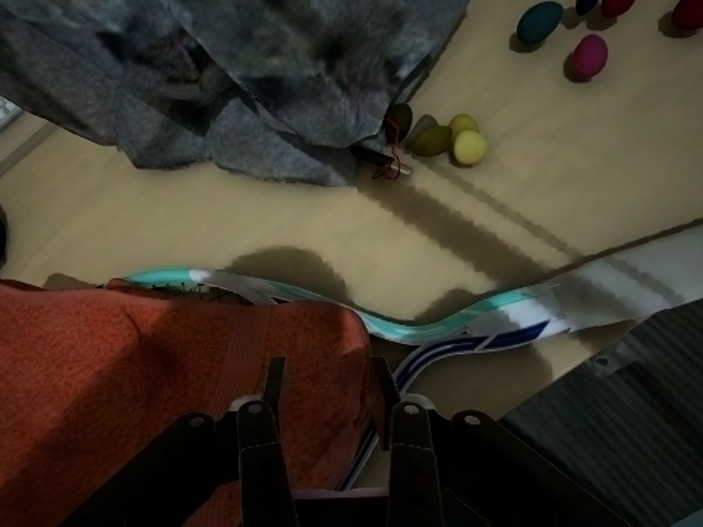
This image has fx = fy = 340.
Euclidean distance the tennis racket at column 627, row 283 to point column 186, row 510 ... 22.7 cm.
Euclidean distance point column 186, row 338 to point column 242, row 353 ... 4.5 cm.
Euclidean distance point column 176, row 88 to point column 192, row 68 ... 1.9 cm.
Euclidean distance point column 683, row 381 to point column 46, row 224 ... 119.7 cm.
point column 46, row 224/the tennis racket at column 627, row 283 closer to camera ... The tennis racket at column 627, row 283.
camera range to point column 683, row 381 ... 82.3 cm.
